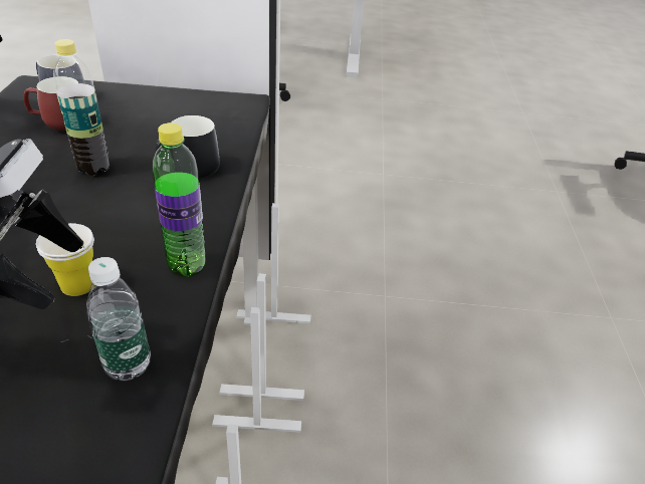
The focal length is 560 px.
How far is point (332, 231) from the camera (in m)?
2.23
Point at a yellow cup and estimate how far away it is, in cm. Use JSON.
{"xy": [76, 276], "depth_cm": 80.7}
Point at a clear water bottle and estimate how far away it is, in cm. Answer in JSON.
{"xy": [121, 306], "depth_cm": 64.8}
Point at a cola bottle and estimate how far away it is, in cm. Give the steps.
Location: (85, 115)
Edges: (67, 56), (96, 173)
Size in pixels = √((96 − 67)² + (173 − 56)²) = 121 px
True size ≈ 21.3 cm
Depth = focal length × true size ÷ size in pixels = 560 × 21.3 ÷ 121 = 98.6 cm
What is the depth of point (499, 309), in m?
1.97
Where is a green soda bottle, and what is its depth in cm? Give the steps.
Location: (183, 196)
Edges: (157, 210), (201, 205)
Size in pixels = √((201 − 157)² + (210 − 205)²) = 44 px
True size ≈ 6.1 cm
Depth = focal length × true size ÷ size in pixels = 560 × 6.1 ÷ 44 = 77.6 cm
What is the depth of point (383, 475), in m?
1.47
